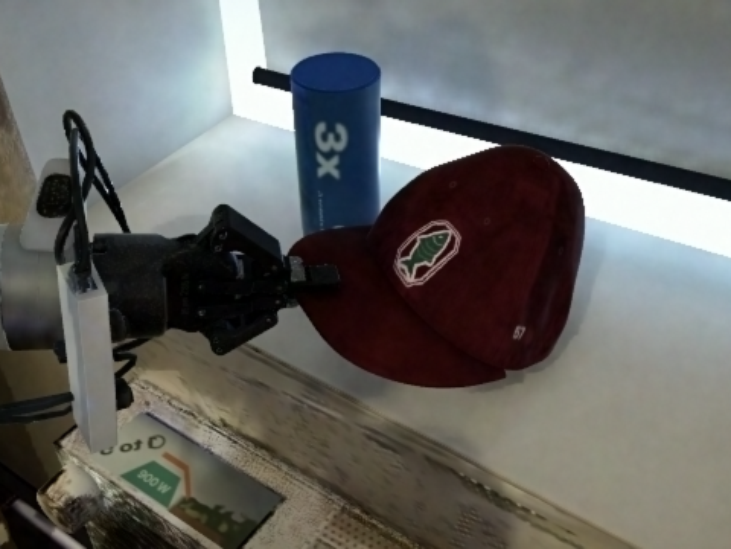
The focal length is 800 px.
From pixel (x=419, y=321), how far is pixel (x=358, y=125), in mm? Reply in plain English. Straight line: 181 mm.
what is distance of the worn whitish-brown block @ (x=69, y=499) to the camera
[mm] Reply in plain English. About 824 mm from the camera.
What is the true 3D distance from the blue container @ (x=347, y=200) to the worn whitish-brown block @ (x=69, y=499), in mm? Reply in plain English. Best guess: 432 mm.
Give the depth of the blue container @ (x=347, y=200) relative to the camera. [mm] Reply in plain English. 716 mm or so.
Looking at this photo, what's the depth of the dark red cap @ (x=430, y=279), in mm? Reply in plain English. I'd say 608 mm.
what is distance of pixel (x=419, y=321) to the camera
[mm] Reply in plain English. 602 mm from the camera.
camera-to-pixel (x=710, y=48) minus camera-to-pixel (x=335, y=263), in mm? Reply in plain English. It's 125 mm farther away.
